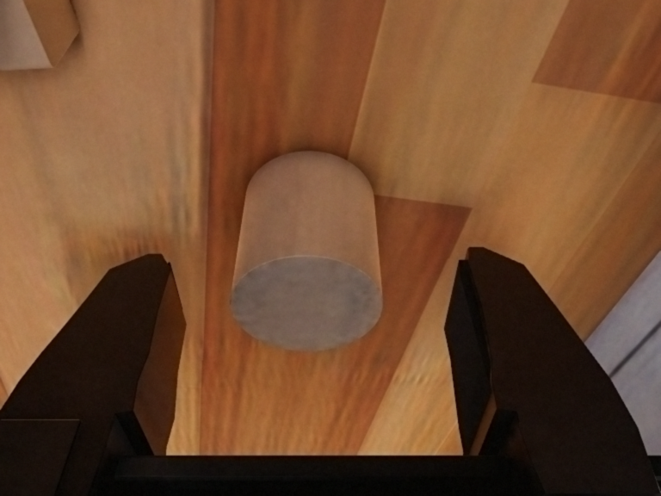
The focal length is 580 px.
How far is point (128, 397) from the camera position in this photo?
8.2cm

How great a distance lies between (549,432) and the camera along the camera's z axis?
0.07 meters

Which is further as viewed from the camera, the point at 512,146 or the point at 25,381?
the point at 512,146

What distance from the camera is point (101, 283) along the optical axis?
10.1 centimetres

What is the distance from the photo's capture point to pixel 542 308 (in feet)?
0.30

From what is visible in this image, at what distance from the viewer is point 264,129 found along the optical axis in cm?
11.6

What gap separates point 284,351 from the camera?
171mm

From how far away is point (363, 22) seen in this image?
0.10 metres

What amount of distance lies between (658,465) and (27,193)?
12.9cm

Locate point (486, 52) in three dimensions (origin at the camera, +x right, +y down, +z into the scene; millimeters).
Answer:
(28, -35, 104)

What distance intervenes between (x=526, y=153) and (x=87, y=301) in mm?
89

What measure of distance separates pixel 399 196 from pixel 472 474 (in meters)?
0.07

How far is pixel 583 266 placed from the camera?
0.14 metres

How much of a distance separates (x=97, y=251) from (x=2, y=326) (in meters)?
0.05

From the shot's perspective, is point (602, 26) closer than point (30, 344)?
Yes

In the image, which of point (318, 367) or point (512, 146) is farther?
point (318, 367)

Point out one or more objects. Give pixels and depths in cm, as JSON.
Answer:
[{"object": "cylinder", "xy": [300, 216], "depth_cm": 10.5}]

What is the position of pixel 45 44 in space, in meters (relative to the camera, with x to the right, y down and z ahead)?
(-0.044, -0.031, 0.089)
